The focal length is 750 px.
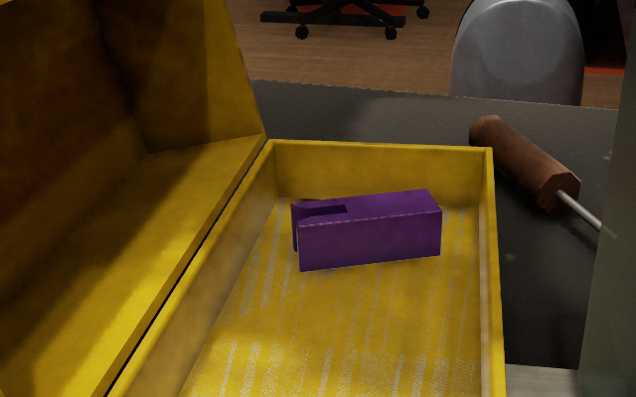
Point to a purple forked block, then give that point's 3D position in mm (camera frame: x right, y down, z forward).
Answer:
(410, 223), at (26, 7, 208)

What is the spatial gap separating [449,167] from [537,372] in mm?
84

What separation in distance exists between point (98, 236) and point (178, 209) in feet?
0.07

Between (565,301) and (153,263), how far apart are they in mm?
117

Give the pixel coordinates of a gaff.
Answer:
(527,176)

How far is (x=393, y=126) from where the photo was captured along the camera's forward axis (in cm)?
34.0

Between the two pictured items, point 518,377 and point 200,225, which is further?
point 200,225

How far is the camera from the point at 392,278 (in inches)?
8.10

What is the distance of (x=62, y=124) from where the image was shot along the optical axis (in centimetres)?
20.9

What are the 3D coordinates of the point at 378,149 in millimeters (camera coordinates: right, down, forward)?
(19, -16, 238)

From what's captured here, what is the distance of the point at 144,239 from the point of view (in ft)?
0.62

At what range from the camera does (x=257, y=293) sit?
202 millimetres

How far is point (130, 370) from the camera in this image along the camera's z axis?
14.4 centimetres

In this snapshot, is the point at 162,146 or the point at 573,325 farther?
the point at 162,146

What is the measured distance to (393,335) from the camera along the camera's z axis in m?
0.18

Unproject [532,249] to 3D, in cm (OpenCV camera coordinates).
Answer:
(6.9, 1.6, 24.1)

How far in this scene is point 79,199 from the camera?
0.694 feet

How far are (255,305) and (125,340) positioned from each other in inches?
2.11

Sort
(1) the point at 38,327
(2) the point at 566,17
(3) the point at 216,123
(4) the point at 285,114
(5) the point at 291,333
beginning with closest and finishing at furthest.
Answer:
(1) the point at 38,327 < (5) the point at 291,333 < (3) the point at 216,123 < (4) the point at 285,114 < (2) the point at 566,17
